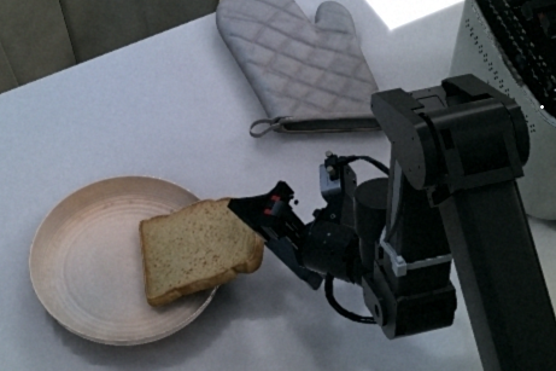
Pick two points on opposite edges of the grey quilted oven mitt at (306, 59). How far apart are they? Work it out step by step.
Real span: about 15.7 cm
Edge pixels: (246, 78), (359, 43)
Apparent span = sqrt((359 - 246)^2 + (78 - 43)^2) = 118 px
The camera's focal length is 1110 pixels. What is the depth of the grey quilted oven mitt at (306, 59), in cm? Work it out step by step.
Depth = focal length * real span / apparent span = 1110 * 15.7 / 118 = 147.7 cm
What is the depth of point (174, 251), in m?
1.281
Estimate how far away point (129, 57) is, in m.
1.517
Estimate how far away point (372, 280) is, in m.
1.093
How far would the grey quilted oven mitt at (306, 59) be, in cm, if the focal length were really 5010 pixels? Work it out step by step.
Depth = focal length * real span / apparent span = 5010 * 15.7 / 118 = 666.6 cm
